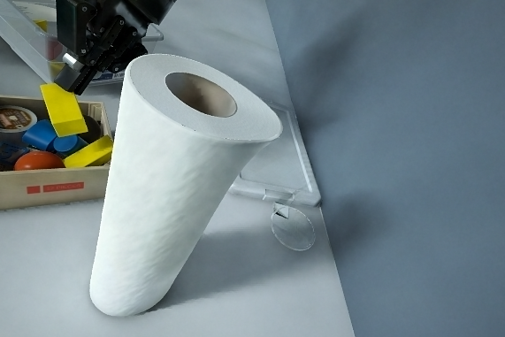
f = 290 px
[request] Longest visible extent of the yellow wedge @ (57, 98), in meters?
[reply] 0.065 meters
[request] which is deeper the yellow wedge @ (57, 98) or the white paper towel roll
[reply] The yellow wedge
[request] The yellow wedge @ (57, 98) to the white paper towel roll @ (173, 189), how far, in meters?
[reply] 0.254 meters
